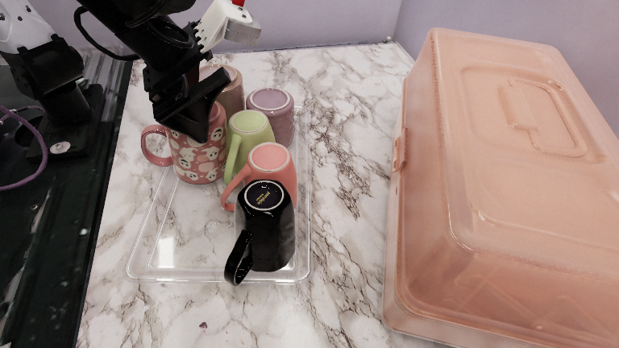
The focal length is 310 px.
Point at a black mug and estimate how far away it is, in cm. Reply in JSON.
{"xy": [275, 206], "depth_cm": 35.0}
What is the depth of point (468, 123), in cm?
31.9
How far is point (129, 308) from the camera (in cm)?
38.0
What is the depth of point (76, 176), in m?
0.507
